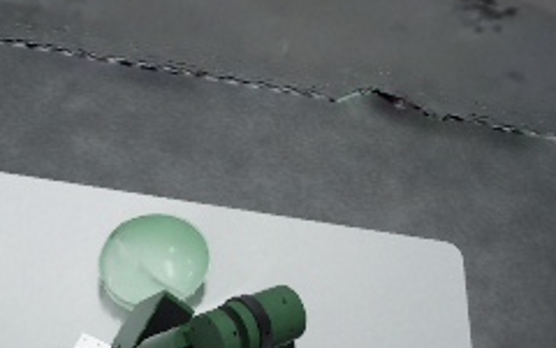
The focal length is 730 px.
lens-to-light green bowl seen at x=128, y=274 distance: 1.066 metres
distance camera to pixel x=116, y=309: 1.038 metres
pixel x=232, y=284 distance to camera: 1.095 metres
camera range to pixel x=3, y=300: 1.018 metres
